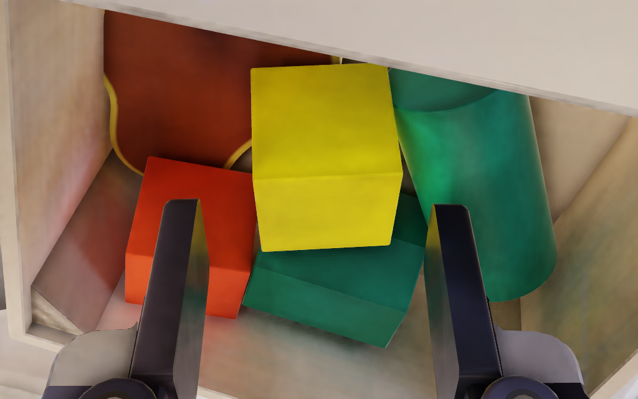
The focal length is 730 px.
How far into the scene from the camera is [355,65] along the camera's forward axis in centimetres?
15.4

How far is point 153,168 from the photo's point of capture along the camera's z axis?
0.181 metres

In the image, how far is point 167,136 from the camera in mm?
186

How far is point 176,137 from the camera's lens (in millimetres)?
186

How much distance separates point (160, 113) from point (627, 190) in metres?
0.111

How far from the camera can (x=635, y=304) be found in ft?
0.470

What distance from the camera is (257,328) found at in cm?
19.1

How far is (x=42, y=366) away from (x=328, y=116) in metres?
0.144

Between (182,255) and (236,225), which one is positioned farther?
(236,225)

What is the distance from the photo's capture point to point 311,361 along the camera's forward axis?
189 mm

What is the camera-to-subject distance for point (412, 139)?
152mm

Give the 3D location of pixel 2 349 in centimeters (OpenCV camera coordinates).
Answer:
(-10.4, 4.9, 23.9)

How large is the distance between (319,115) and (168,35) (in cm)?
4.1

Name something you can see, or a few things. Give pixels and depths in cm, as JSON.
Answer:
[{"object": "yellow cube", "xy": [333, 189], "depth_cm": 14.2}]

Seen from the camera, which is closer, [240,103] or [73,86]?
[73,86]

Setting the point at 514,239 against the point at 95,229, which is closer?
the point at 514,239

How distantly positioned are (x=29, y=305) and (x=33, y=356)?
7.6 centimetres

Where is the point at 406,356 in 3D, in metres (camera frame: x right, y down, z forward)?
(0.024, 0.043, 0.198)
